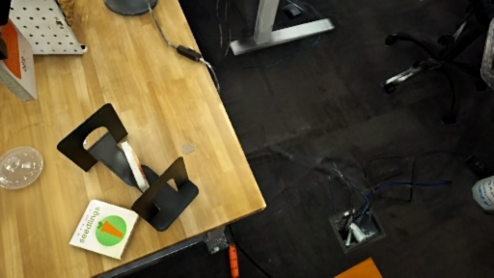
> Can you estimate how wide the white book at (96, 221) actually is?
4.0 inches.
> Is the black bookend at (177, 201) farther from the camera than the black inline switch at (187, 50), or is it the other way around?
The black inline switch.
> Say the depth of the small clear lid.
24.6 inches.
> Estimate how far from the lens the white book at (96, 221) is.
23.5 inches.
